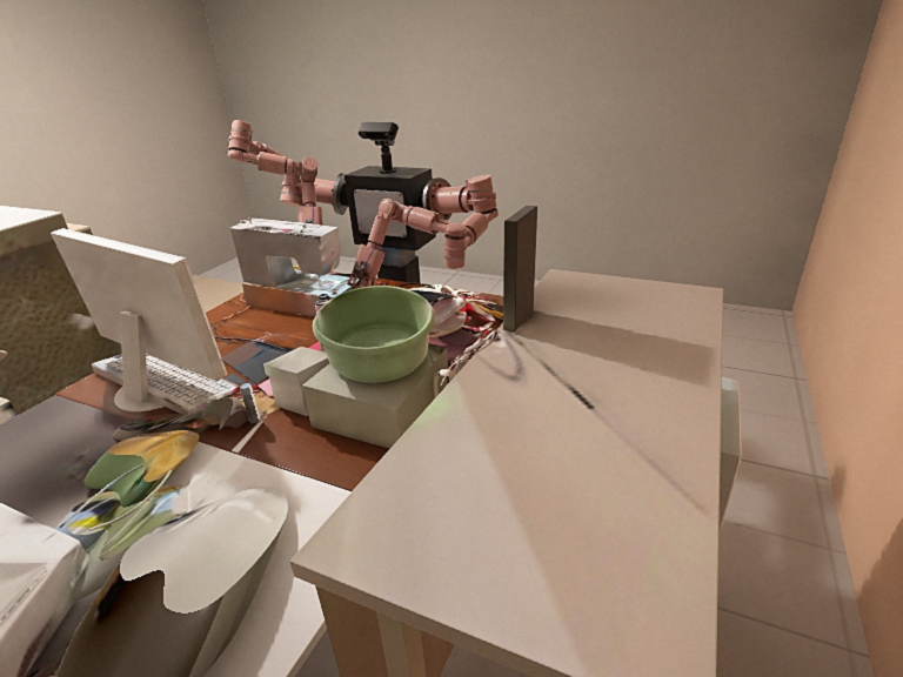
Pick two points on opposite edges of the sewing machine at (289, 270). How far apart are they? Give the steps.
True size ~ 31.3 cm
Edge pixels: (285, 312), (294, 222)
Apparent size = sqrt((294 - 285)**2 + (312 - 222)**2) = 90 px
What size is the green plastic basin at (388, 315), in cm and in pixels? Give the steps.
True size ~ 26.1 cm
Edge pixels: (314, 333), (429, 333)
Apparent size = 429 - 314 = 115 px
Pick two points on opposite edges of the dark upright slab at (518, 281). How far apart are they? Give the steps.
True size ~ 26.8 cm
Edge pixels: (517, 327), (521, 208)
Apparent size = sqrt((521 - 517)**2 + (327 - 208)**2) = 119 px
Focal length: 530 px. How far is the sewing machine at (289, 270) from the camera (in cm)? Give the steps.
Depth = focal length * true size / apparent size = 530 * 31.3 / 90 = 184.3 cm
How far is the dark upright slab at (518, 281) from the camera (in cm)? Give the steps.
Depth = focal length * true size / apparent size = 530 * 26.8 / 119 = 119.4 cm
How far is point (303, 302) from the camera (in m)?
1.793
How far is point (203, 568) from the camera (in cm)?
84.4
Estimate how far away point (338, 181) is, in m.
2.083
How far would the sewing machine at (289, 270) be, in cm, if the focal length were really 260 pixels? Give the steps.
Depth = focal length * true size / apparent size = 260 * 31.3 / 90 = 90.4 cm
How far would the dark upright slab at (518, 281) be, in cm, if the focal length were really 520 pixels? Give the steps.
Depth = focal length * true size / apparent size = 520 * 26.8 / 119 = 117.1 cm
